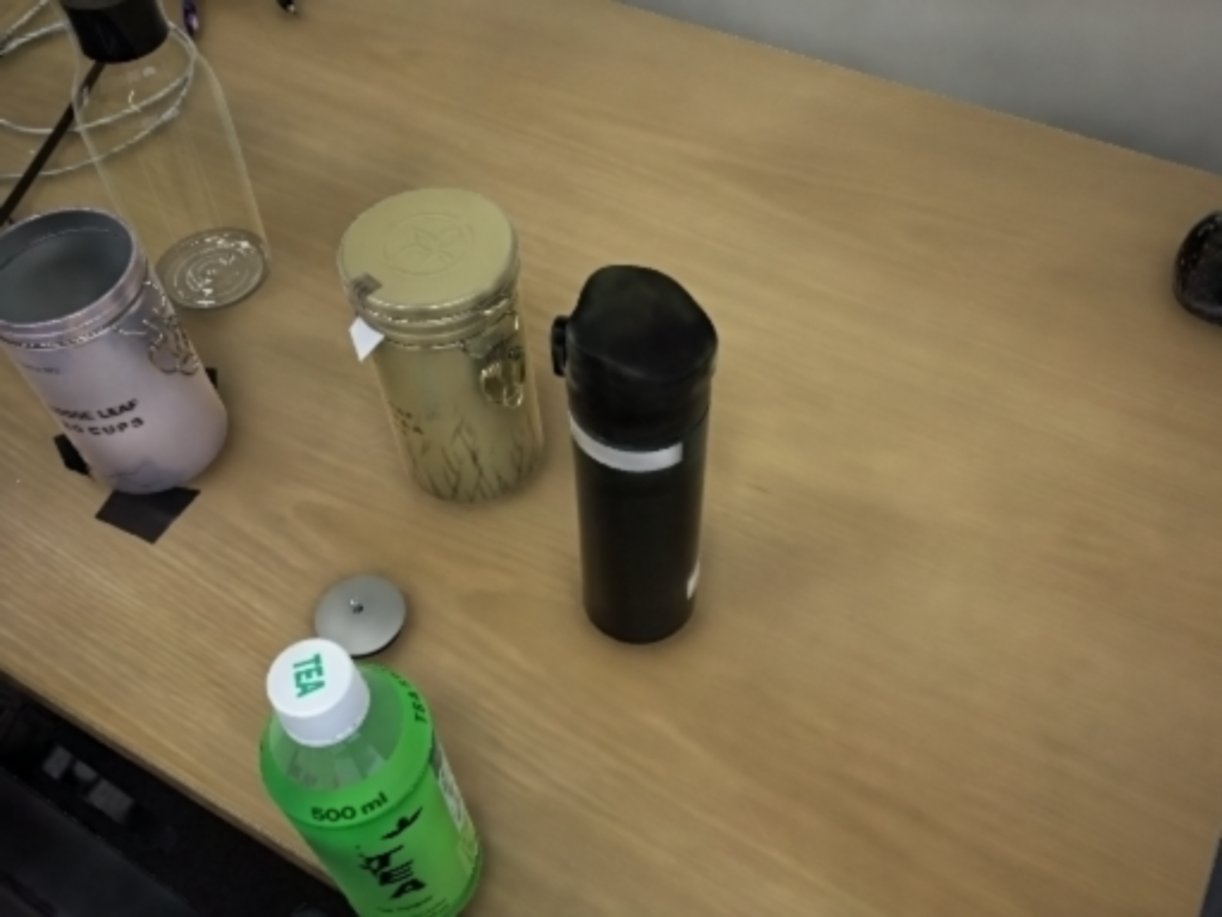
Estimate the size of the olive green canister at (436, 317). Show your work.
Physical size ≈ 18.6 cm
Opposite edges: (420, 188), (459, 503)
Apparent size = √((459 − 420)² + (503 − 188)²) = 317 px
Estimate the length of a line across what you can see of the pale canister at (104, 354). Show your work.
Physical size ≈ 17.3 cm
Opposite edges: (27, 217), (178, 484)
Apparent size = √((178 − 27)² + (484 − 217)²) = 307 px
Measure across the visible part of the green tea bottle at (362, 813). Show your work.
Physical size ≈ 6.2 cm
Opposite edges: (309, 845), (448, 763)
Apparent size = √((448 − 309)² + (845 − 763)²) = 161 px
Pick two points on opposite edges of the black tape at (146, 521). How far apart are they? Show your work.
Physical size ≈ 5.1 cm
Opposite edges: (97, 518), (181, 515)
Apparent size = √((181 − 97)² + (518 − 515)²) = 84 px
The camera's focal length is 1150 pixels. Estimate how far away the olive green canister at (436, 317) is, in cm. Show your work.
Depth = focal length × physical size ÷ apparent size = 1150 × 18.6 ÷ 317 = 67.5 cm
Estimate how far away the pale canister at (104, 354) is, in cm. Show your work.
Depth = focal length × physical size ÷ apparent size = 1150 × 17.3 ÷ 307 = 64.8 cm
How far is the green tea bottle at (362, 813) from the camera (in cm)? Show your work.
Depth = focal length × physical size ÷ apparent size = 1150 × 6.2 ÷ 161 = 44.3 cm
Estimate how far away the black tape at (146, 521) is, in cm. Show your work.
Depth = focal length × physical size ÷ apparent size = 1150 × 5.1 ÷ 84 = 69.8 cm
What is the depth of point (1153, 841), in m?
0.56
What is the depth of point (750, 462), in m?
0.70
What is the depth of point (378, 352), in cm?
60.5
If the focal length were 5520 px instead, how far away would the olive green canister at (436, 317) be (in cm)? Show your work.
Depth = focal length × physical size ÷ apparent size = 5520 × 18.6 ÷ 317 = 323.9 cm
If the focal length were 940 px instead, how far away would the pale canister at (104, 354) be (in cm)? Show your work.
Depth = focal length × physical size ÷ apparent size = 940 × 17.3 ÷ 307 = 53.0 cm
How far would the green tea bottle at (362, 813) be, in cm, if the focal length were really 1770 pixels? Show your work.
Depth = focal length × physical size ÷ apparent size = 1770 × 6.2 ÷ 161 = 68.2 cm
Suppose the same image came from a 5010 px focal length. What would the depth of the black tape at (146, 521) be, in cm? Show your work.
Depth = focal length × physical size ÷ apparent size = 5010 × 5.1 ÷ 84 = 304.2 cm
